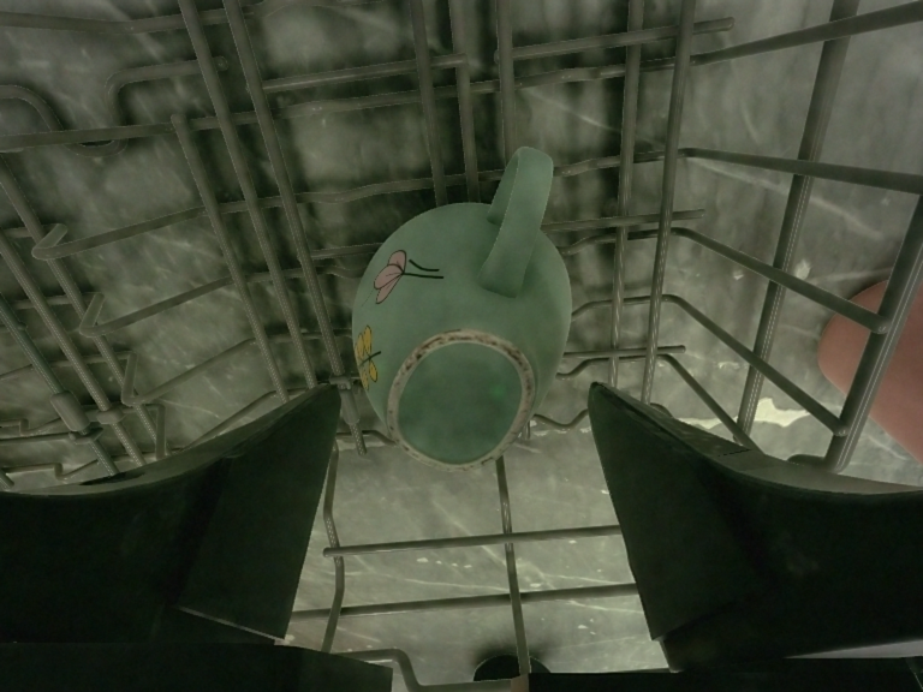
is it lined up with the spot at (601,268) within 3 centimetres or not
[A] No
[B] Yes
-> [A] No
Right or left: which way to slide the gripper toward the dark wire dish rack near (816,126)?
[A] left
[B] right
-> [B] right
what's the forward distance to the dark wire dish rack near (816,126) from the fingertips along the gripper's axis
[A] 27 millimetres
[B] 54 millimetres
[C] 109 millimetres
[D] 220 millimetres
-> [A] 27 millimetres
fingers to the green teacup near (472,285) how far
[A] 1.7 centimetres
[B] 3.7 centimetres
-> [B] 3.7 centimetres
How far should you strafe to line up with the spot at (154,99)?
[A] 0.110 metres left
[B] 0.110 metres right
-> [A] 0.110 metres left
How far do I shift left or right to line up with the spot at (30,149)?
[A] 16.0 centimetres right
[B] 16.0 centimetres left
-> [B] 16.0 centimetres left
